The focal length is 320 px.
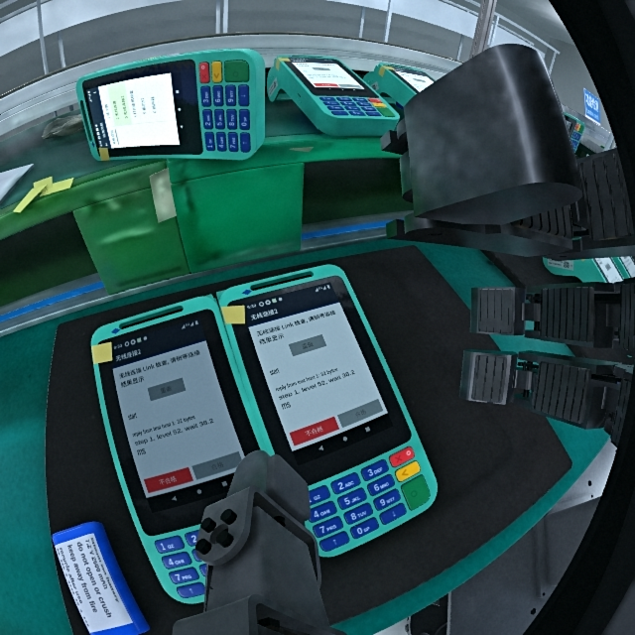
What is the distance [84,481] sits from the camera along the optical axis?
5.48 inches

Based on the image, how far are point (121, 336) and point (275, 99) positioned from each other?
30.6cm

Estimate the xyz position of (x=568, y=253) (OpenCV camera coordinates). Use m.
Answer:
(0.069, -0.018, 0.068)

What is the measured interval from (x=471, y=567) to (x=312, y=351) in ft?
0.55

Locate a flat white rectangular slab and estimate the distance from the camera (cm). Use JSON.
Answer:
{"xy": [7, 181], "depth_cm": 17.9}

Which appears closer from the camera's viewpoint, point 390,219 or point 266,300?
point 266,300

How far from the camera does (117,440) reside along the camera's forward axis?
0.12 metres

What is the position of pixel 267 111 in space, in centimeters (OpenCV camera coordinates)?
(-5.2, -21.4, 28.1)

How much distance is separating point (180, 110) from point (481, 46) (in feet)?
2.95

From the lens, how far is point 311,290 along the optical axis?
17.7cm

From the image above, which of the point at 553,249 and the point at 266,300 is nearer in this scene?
the point at 553,249

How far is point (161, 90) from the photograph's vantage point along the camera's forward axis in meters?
0.15

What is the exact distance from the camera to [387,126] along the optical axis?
0.775 ft

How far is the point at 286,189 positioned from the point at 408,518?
24.6 cm

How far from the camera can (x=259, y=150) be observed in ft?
0.70

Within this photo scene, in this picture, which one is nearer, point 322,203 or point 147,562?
point 147,562

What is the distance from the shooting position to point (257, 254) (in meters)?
0.28

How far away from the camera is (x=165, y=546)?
107 millimetres
